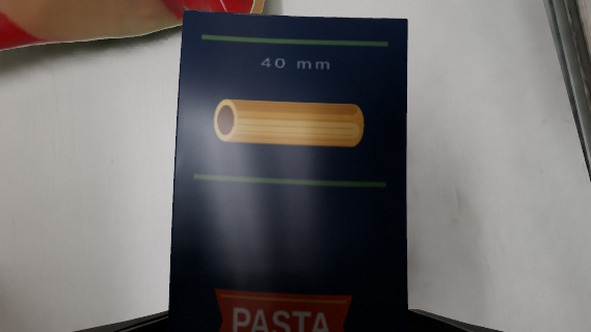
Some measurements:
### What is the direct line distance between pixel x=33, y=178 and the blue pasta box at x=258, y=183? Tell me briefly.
Around 0.234 m, point to point.

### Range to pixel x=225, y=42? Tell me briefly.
Roughly 0.099 m.

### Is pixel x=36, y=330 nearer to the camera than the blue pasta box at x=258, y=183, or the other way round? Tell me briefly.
The blue pasta box at x=258, y=183.

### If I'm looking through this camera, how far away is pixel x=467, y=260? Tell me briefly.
Maybe 0.227 m.

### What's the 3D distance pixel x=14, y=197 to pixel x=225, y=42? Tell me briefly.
It comes to 0.240 m.

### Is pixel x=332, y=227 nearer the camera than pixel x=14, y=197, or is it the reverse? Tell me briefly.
I'd say pixel x=332, y=227.

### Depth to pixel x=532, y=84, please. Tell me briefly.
About 0.239 m.

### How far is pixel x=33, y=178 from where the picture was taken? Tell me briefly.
About 0.240 m.

